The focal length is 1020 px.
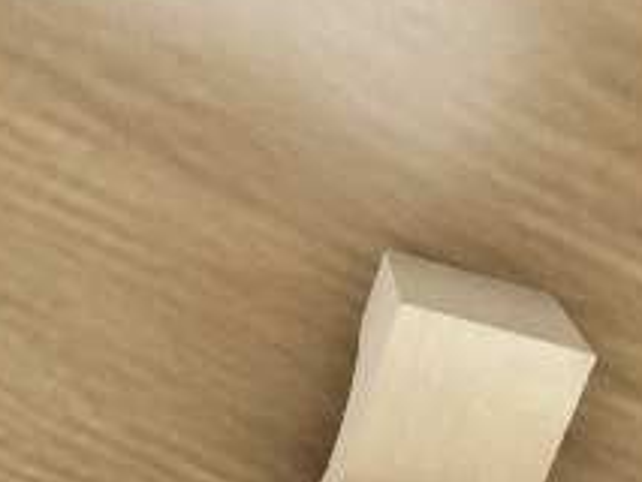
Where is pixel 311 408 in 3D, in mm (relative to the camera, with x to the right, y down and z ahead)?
(-2, 30, 179)

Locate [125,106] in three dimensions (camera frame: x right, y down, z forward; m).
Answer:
(-0.031, -0.021, 0.166)

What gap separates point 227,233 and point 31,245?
0.033 m

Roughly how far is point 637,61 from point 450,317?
0.176ft

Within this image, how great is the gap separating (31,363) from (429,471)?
73 millimetres

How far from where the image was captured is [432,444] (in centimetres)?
14.9

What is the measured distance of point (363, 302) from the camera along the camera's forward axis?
17.4cm

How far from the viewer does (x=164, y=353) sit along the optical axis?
17.6 cm

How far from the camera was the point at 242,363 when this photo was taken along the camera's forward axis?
0.177m

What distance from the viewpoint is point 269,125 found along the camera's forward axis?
16.7cm

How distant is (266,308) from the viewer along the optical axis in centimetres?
17.4

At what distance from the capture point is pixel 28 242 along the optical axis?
0.171 meters

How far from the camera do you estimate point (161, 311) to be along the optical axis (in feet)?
0.572

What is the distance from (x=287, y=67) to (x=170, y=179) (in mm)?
26

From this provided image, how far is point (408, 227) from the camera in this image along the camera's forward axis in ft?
0.561

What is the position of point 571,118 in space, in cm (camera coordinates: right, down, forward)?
(4.0, -1.9, 16.7)
